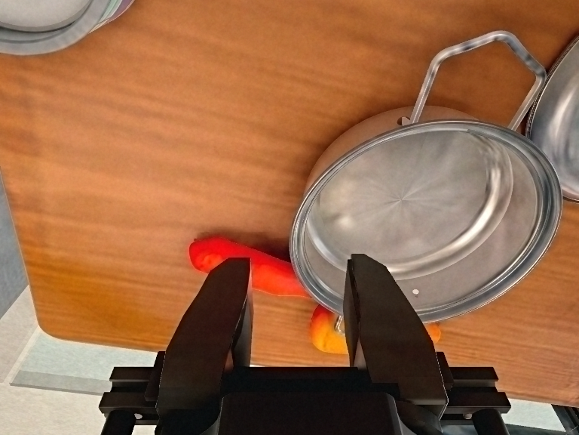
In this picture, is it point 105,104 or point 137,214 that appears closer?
point 105,104

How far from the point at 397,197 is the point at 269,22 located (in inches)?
3.51

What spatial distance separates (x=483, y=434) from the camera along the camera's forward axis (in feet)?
0.30

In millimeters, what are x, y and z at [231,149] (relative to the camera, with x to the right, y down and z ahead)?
(-24, -28, 156)

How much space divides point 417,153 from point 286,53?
0.07m

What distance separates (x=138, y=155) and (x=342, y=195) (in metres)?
0.09

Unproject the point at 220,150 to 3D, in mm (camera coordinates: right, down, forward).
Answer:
(-28, -27, 157)

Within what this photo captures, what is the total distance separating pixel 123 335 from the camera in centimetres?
23.1

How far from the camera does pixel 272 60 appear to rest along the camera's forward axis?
0.14 m

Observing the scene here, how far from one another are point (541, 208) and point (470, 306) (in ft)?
0.17

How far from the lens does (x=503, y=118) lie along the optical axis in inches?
5.89

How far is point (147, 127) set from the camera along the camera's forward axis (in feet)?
0.49

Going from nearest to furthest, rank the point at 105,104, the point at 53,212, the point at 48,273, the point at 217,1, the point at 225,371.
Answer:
1. the point at 225,371
2. the point at 217,1
3. the point at 105,104
4. the point at 53,212
5. the point at 48,273

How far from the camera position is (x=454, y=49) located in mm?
110

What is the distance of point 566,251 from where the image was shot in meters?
0.19

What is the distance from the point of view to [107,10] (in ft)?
0.33

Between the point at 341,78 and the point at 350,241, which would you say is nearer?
the point at 341,78
